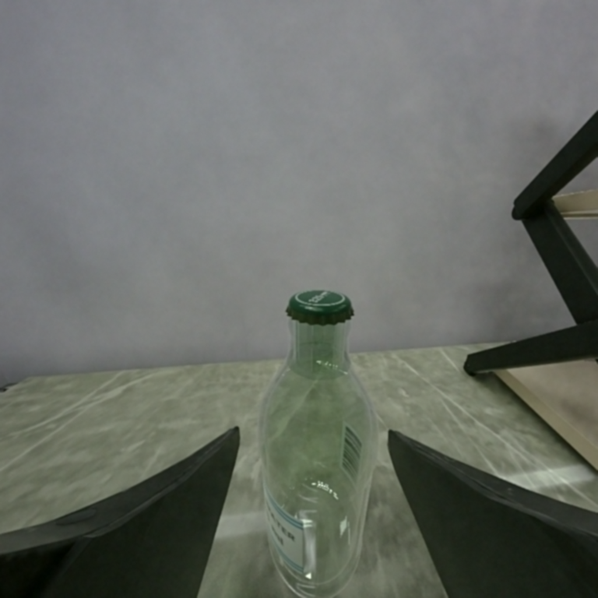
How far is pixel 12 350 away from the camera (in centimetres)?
26.9

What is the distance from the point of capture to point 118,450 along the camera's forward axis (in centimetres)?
18.8

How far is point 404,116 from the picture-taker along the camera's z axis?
23.8 centimetres

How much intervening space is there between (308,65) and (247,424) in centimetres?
39.1

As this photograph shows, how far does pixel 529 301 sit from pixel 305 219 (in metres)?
0.420

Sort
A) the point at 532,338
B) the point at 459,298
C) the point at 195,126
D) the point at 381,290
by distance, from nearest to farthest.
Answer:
the point at 532,338 → the point at 195,126 → the point at 381,290 → the point at 459,298

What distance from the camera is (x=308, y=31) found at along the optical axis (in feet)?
0.669

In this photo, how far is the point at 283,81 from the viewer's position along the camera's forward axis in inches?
8.42

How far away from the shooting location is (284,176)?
242 mm

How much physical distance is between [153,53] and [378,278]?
1.158ft

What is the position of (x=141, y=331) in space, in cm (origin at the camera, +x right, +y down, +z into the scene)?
(-22.4, 4.6, 28.2)

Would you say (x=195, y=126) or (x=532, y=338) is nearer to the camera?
(x=532, y=338)

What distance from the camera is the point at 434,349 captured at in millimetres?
349

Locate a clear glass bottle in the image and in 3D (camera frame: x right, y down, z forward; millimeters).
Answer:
[327,453], at (11, 59, 75)

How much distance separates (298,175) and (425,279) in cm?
24.1

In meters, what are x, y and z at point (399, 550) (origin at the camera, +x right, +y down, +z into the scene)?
(0.065, 0.163, 0.128)

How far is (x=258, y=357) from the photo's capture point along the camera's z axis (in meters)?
0.318

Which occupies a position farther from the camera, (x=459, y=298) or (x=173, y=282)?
(x=459, y=298)
